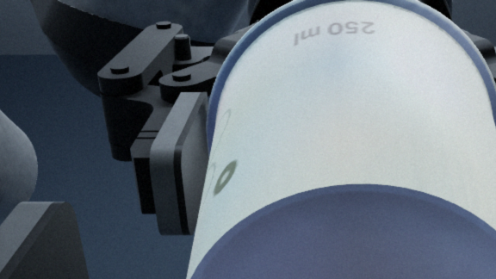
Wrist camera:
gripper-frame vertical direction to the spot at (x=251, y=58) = up
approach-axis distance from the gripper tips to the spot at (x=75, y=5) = 25.3 centimetres
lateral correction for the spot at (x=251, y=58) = left
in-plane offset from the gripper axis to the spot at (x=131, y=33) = left: 10.2 centimetres, then down: 3.0 centimetres
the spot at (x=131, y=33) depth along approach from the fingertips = 24.3 centimetres
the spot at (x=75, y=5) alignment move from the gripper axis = left: 13.2 centimetres, then down: 1.9 centimetres
